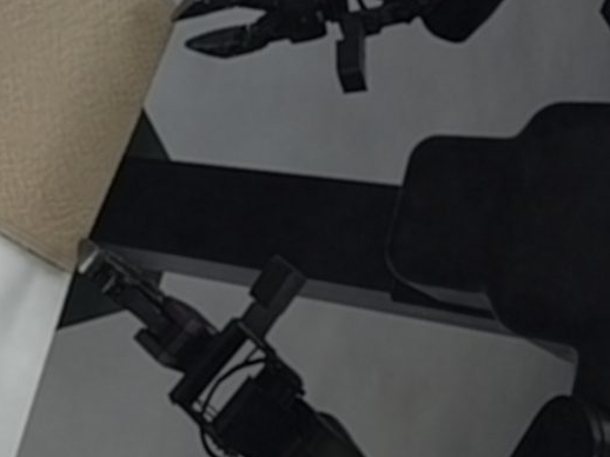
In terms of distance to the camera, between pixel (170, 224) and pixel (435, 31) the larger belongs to pixel (170, 224).
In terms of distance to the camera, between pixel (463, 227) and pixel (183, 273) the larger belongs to pixel (183, 273).
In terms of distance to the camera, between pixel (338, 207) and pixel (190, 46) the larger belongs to pixel (338, 207).
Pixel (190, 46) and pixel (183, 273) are 2.0 feet apart.
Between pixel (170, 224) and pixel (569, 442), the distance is 2.6 feet.
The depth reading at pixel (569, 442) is 3.3 feet.
